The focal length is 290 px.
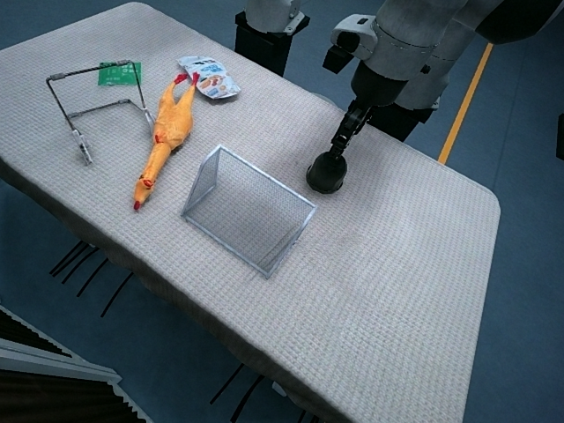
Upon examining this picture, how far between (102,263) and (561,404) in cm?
194.9

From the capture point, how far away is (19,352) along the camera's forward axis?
17.37 inches

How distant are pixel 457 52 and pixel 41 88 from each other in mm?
974

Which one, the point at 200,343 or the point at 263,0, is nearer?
the point at 263,0

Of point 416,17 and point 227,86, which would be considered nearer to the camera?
point 416,17

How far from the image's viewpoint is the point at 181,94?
2.323 ft

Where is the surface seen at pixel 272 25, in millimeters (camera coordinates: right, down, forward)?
(-32, -572, 900)

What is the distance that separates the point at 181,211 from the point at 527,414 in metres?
1.556

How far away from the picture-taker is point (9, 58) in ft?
2.121

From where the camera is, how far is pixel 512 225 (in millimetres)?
1775

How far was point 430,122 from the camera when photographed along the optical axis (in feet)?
7.053

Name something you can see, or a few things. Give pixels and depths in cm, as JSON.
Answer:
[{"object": "white snack bag", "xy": [213, 70], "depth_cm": 73.0}, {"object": "orange rubber chicken", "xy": [171, 131], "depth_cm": 56.7}, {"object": "black cup", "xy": [330, 180], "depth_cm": 59.8}, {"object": "silver wire stand", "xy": [151, 121], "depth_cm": 58.7}, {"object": "white toy goal", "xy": [230, 192], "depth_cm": 46.8}]

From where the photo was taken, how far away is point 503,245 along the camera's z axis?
1.676 metres

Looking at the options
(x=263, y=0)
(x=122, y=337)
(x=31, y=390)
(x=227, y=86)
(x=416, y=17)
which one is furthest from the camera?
(x=122, y=337)

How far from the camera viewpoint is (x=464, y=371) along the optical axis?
1.661ft

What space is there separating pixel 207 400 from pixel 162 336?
273 mm

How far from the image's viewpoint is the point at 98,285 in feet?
3.563

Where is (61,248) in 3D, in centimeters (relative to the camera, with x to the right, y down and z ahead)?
(-90.5, 15.0, 112.5)
